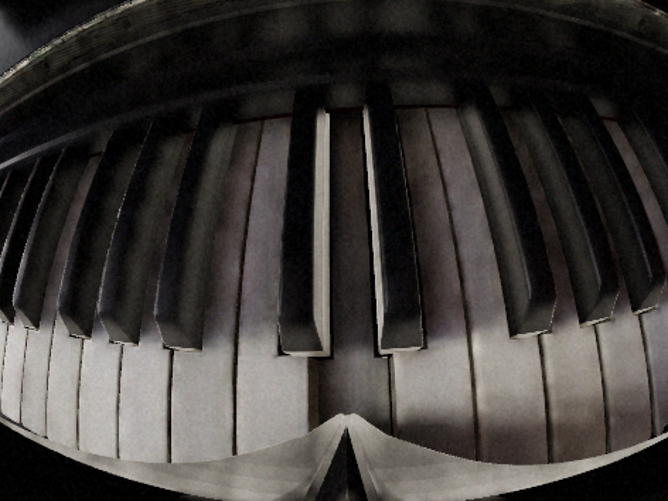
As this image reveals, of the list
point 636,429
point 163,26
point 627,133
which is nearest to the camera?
point 636,429

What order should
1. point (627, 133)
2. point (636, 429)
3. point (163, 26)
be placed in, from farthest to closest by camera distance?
point (627, 133) → point (163, 26) → point (636, 429)

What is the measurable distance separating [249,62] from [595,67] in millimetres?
150

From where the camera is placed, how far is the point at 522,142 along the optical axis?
11.4 cm

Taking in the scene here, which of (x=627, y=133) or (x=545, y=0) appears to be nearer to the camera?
(x=545, y=0)

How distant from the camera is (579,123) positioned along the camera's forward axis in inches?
4.23

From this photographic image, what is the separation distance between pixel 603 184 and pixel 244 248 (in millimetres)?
141

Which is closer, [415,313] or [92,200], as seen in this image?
[415,313]

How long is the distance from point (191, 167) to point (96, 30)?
72 millimetres

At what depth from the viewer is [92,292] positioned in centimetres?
10.7

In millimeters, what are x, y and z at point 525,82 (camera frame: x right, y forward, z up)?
(79, 108, 70)

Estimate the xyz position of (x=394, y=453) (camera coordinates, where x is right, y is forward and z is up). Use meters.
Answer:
(0.008, 0.037, -0.026)

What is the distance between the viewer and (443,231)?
103 mm

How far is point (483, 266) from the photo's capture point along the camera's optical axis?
96 millimetres

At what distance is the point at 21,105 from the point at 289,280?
0.597 feet

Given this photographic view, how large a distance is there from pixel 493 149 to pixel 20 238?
226 millimetres

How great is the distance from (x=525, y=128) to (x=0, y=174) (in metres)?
0.32

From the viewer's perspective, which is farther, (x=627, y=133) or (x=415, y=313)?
(x=627, y=133)

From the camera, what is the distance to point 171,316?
0.292 feet

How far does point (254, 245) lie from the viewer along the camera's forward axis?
0.11 metres

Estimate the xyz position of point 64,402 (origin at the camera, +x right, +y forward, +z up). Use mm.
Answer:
(-109, 91, -61)

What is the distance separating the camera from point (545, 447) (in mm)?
71

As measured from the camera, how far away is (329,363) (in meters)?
0.10
